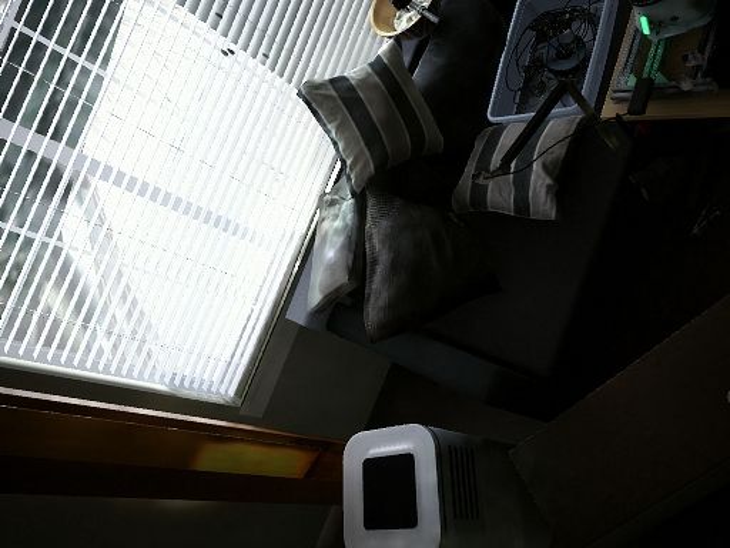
Comparing how far the surface at [703, 388] and the black cables at [588, 19] are from the camera, the nearer is the surface at [703, 388].
distance from the striped pillow at [358, 104] to the dark pillow at [401, 234] is roughly 0.5 m
The direct distance between the surface at [703, 388] and the black cables at [588, 19] works out to 1.4 m.
The front-to-back separation from the surface at [645, 505] back to the surface at [375, 150] is 0.4 m.
From where the picture was taken, the dark pillow at [401, 234] is about 2.1 m away.
